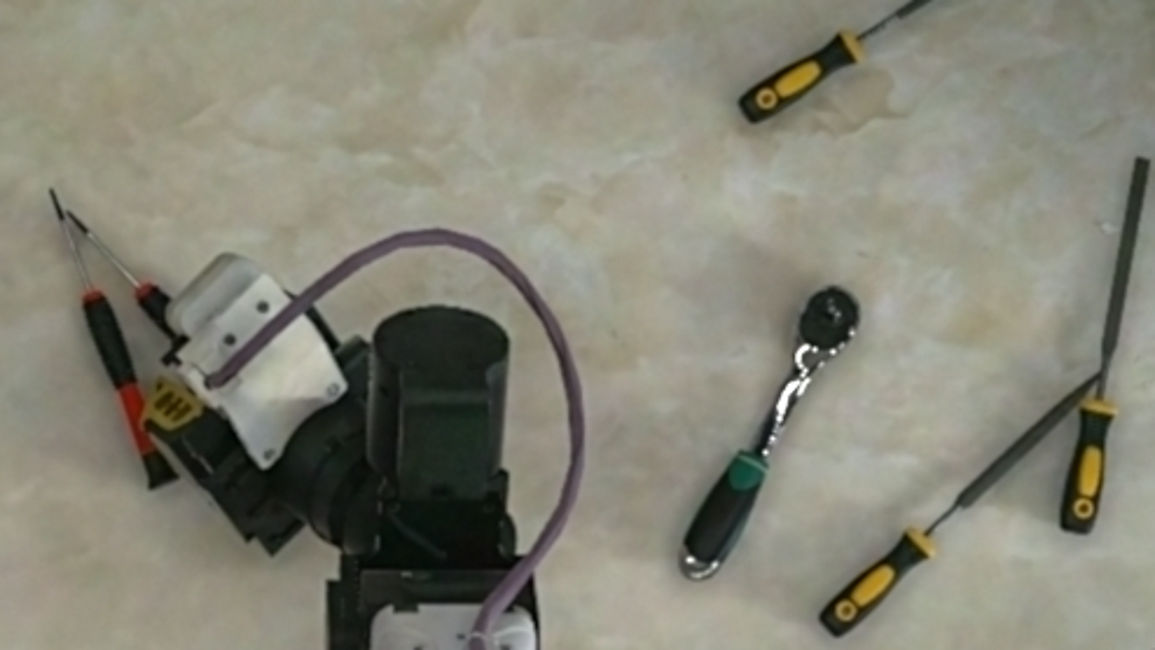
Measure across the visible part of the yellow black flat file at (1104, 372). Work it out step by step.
Actual size ~ 17.8 cm
Endpoints: (1073, 535), (1146, 159)
Size in pixels = sqrt((1146 - 1073)**2 + (535 - 159)**2) = 383 px
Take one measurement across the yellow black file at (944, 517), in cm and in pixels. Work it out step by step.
Actual size ~ 17.4 cm
Endpoints: (825, 629), (1098, 373)
Size in pixels = sqrt((1098 - 825)**2 + (629 - 373)**2) = 374 px
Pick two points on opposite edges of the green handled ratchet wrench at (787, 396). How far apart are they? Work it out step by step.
Actual size ~ 15.1 cm
Endpoints: (694, 581), (844, 287)
Size in pixels = sqrt((844 - 694)**2 + (581 - 287)**2) = 330 px
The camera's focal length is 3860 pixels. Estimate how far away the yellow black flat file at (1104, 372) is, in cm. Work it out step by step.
Distance = focal length * actual size / size in pixels = 3860 * 17.8 / 383 = 179.4 cm
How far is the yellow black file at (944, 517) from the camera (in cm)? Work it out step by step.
Distance = focal length * actual size / size in pixels = 3860 * 17.4 / 374 = 179.6 cm
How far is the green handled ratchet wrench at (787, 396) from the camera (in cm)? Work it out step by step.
Distance = focal length * actual size / size in pixels = 3860 * 15.1 / 330 = 176.6 cm
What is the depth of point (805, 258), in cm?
176.6
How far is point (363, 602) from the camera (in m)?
1.561
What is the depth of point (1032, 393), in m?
1.763
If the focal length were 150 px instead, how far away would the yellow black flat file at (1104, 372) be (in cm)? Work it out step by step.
Distance = focal length * actual size / size in pixels = 150 * 17.8 / 383 = 7.0 cm
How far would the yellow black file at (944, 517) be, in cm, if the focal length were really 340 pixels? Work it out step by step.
Distance = focal length * actual size / size in pixels = 340 * 17.4 / 374 = 15.8 cm
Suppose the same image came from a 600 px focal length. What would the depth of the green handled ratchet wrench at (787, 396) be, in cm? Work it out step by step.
Distance = focal length * actual size / size in pixels = 600 * 15.1 / 330 = 27.5 cm
